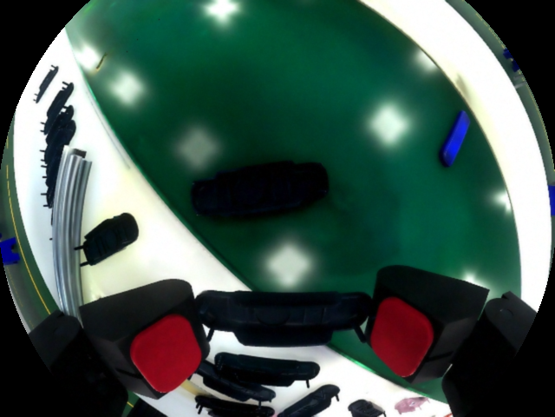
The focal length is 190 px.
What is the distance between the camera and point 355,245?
12.8cm

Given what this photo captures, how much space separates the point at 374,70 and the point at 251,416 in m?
0.372

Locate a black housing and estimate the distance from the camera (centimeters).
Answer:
(73, 129), 11.2 centimeters

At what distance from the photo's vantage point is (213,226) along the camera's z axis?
0.419ft

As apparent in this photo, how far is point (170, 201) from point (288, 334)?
0.117 meters

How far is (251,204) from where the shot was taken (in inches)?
4.79

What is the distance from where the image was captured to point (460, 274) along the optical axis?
130 mm

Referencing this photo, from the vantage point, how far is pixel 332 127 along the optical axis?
0.408 feet

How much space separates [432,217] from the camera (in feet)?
0.417

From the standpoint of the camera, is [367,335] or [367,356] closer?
[367,335]

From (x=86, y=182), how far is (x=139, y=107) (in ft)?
0.288

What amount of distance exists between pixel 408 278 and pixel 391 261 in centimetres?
6.9

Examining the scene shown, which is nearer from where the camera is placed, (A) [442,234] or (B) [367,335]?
(B) [367,335]

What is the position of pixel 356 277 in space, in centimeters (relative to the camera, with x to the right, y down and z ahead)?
(5.9, 5.1, 12.9)

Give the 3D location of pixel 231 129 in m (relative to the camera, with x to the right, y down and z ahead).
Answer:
(-0.032, -0.055, 0.124)

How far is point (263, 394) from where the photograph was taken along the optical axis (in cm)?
13.0

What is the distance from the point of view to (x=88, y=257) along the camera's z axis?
0.400 ft

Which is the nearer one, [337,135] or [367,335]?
[367,335]
